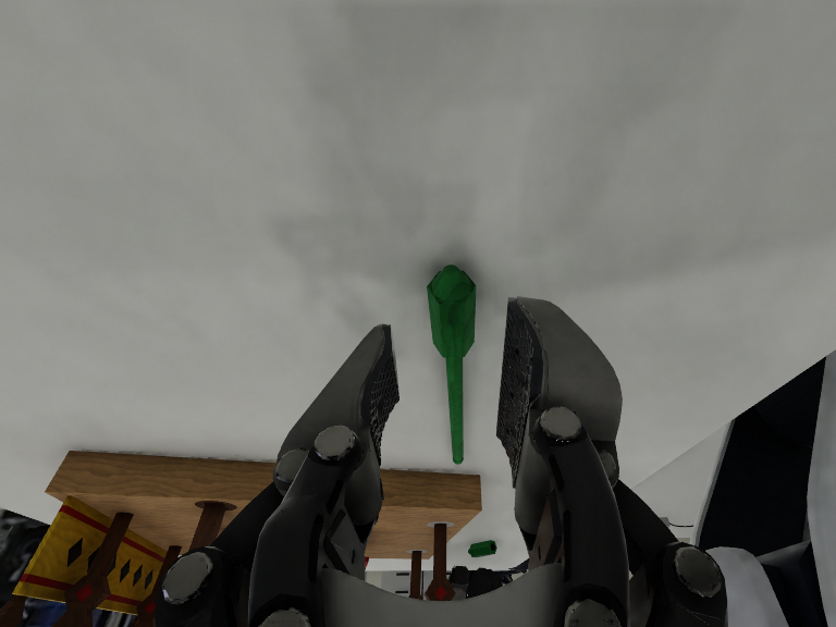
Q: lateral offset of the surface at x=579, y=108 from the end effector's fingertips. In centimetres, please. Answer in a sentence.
The side-to-side move that centers the gripper on the surface at x=579, y=108 is 3.6 centimetres right.
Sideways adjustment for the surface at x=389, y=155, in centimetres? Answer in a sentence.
With respect to the gripper tips, the lateral displacement of the surface at x=389, y=155 is 1.7 centimetres left.
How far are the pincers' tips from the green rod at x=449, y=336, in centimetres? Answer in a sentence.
From the fingertips, the distance to the green rod at x=449, y=336 comes to 2.6 centimetres.
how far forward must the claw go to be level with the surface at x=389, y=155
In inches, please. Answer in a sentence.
The remaining forward travel before the fingers are even with the surface at x=389, y=155 is 0.9 inches.
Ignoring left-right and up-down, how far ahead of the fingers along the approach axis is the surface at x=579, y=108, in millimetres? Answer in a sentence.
The fingertips would come level with the surface at x=579, y=108 after a forward move of 21 millimetres.
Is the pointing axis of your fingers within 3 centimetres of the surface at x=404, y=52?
No
